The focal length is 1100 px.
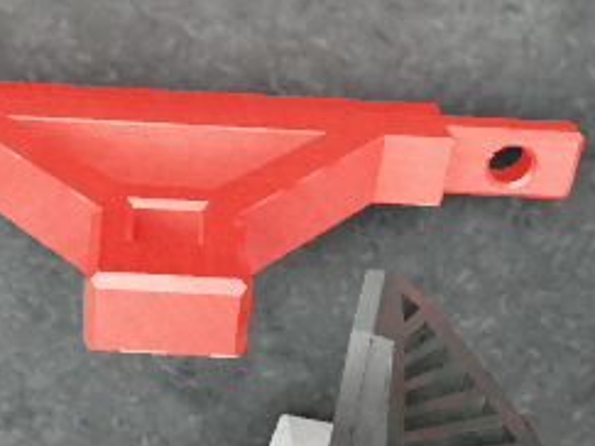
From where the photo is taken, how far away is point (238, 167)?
0.145 m

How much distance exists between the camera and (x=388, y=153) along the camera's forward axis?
0.146 m

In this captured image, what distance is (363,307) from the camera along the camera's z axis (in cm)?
11.0

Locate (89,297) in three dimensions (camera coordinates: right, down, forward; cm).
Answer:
(-2.1, 0.8, 11.0)

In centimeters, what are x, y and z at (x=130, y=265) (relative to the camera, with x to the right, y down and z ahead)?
(-1.7, 0.4, 11.1)

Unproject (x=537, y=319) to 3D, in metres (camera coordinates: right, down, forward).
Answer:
(0.036, 0.015, 0.177)

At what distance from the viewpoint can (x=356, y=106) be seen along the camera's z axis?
0.151m

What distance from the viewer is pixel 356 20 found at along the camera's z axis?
0.148m

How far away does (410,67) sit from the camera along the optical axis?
0.153 meters

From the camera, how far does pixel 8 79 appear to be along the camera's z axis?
0.146 m

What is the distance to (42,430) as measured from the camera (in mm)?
179

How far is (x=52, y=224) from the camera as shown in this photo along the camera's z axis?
0.418 ft
